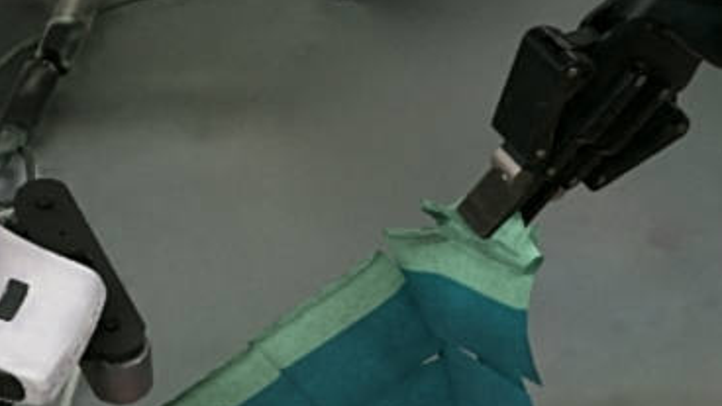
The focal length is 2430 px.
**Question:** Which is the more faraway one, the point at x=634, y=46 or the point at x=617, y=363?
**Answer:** Farther: the point at x=617, y=363

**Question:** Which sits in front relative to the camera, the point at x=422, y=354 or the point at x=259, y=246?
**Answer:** It looks like the point at x=422, y=354 is nearer.

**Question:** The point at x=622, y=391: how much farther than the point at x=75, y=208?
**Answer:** Roughly 1.93 meters farther from the camera.

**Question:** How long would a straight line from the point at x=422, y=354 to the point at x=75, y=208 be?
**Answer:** It comes to 0.20 meters.

